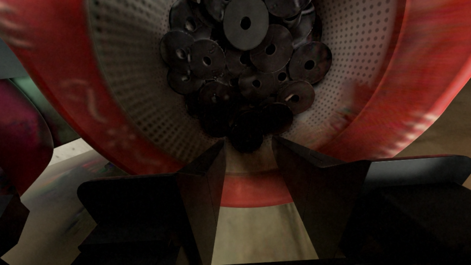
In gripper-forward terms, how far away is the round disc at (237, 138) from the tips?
1.8 centimetres.
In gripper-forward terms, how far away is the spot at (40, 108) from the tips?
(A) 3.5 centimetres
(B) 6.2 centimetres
B
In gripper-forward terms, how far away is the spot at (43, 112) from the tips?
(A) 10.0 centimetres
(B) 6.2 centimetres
B
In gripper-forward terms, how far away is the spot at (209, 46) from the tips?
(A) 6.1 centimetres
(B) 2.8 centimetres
B
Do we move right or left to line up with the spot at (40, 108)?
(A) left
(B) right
A
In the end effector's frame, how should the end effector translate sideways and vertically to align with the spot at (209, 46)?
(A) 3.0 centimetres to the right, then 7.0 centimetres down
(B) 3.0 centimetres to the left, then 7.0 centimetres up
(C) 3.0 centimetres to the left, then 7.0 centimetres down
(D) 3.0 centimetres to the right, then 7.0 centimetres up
B
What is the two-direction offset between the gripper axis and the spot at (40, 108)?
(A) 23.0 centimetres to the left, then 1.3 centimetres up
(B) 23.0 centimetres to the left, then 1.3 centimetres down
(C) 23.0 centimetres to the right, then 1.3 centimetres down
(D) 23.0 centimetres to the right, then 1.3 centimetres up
A
